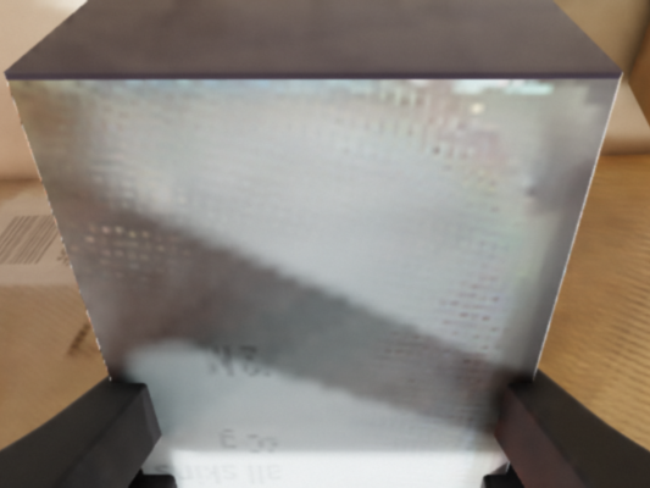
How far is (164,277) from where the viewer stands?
63 millimetres

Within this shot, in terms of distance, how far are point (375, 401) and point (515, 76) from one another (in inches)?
1.68

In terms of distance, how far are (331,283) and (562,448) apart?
2.7 cm

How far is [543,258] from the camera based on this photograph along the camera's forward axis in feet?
0.198

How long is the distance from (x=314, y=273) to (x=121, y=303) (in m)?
0.021

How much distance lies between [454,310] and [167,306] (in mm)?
31

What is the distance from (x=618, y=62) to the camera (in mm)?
294

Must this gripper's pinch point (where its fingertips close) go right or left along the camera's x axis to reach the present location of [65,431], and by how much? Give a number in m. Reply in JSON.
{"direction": "left", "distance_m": 0.027}

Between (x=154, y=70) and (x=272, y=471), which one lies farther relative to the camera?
(x=272, y=471)

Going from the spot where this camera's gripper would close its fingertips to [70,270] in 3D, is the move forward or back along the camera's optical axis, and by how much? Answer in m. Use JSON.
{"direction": "forward", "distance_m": 0.219}

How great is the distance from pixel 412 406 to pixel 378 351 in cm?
1.1

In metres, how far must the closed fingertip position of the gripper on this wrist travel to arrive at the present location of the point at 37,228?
0.306

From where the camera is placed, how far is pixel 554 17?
0.061m

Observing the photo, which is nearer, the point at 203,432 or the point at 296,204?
the point at 296,204

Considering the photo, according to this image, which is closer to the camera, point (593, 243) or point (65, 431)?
point (65, 431)

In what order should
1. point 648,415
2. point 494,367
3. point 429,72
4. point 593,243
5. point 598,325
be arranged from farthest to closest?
point 593,243 → point 598,325 → point 648,415 → point 494,367 → point 429,72

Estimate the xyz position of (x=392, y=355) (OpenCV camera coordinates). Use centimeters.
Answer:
(0.8, 1.3, 6.9)

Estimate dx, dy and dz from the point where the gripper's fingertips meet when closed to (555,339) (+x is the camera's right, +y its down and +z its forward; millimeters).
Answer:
(89, 19, 135)

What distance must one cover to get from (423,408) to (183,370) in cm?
3.0

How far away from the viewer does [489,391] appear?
73 millimetres

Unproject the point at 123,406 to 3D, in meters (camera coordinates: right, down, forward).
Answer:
(-0.022, 0.018, 0.067)

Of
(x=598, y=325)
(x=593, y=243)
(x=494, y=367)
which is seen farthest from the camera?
(x=593, y=243)

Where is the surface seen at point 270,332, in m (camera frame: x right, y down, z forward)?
(-0.006, 0.010, 0.067)

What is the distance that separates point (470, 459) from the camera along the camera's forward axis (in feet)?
0.267

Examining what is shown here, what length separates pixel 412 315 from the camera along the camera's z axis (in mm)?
65

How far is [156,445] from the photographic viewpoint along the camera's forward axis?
0.264 ft

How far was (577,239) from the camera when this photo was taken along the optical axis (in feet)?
0.910
